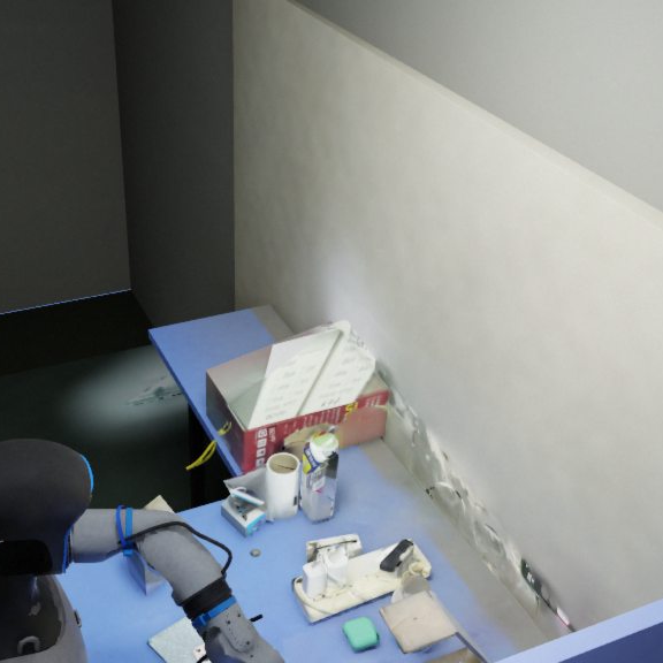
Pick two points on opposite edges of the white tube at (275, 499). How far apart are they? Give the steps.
Real size ≈ 9.9 cm
Edge pixels: (260, 468), (286, 519)
Size in the image = √((286 - 260)² + (519 - 468)²) = 57 px
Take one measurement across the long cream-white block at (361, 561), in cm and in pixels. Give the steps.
Real size ≈ 20.8 cm
Edge pixels: (291, 589), (413, 541)
Size in the image = √((413 - 291)² + (589 - 541)²) = 131 px
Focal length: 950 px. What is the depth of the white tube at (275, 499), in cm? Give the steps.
Distance from the camera = focal length · real size / size in the image = 950 · 9.9 / 57 = 165.0 cm
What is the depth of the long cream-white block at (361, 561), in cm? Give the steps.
Distance from the camera = focal length · real size / size in the image = 950 · 20.8 / 131 = 150.8 cm
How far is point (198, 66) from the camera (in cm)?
246.9
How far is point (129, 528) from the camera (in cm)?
115.0
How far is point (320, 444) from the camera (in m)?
1.558
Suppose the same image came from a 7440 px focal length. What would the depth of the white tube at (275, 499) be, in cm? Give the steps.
Distance from the camera = focal length · real size / size in the image = 7440 · 9.9 / 57 = 1292.2 cm
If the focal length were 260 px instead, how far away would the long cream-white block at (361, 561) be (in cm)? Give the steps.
Distance from the camera = focal length · real size / size in the image = 260 · 20.8 / 131 = 41.3 cm
